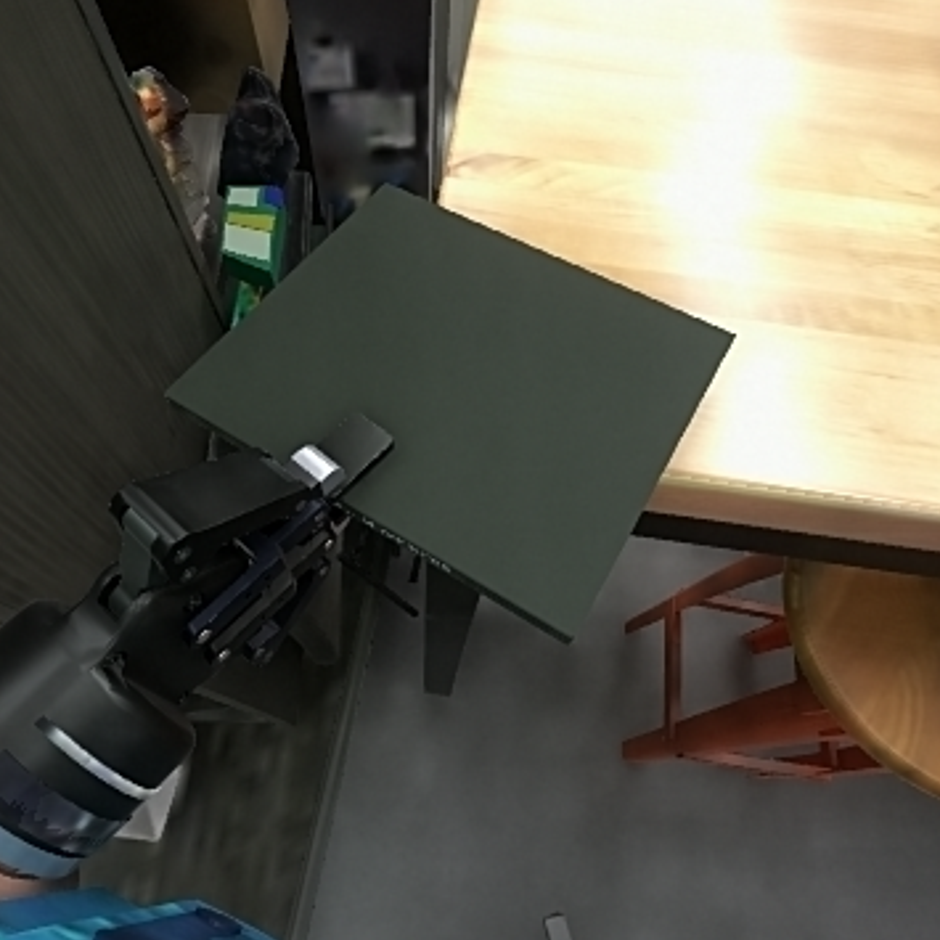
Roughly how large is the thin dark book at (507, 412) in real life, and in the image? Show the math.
True size ~ 19.8 cm
Edge pixels: (275, 288), (653, 491)
Apparent size = sqrt((653 - 275)**2 + (491 - 288)**2) = 429 px
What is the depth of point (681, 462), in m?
0.28
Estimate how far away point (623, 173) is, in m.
0.36
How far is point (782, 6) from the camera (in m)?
0.44
